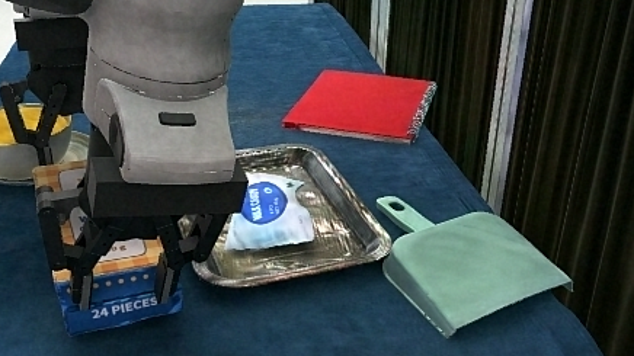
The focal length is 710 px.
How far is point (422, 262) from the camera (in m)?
0.635
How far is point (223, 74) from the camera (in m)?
0.438
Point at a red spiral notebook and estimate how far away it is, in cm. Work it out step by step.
Pixel: (358, 109)
Edges: (301, 98), (425, 113)
Size in pixels = sqrt((425 - 301)^2 + (113 - 98)^2) = 125 px
Real size ≈ 18.0 cm
Depth = focal length * real size / size in pixels = 710 * 18.0 / 125 = 102.2 cm
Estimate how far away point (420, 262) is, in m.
0.635
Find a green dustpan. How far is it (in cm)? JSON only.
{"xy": [480, 268], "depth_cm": 63.0}
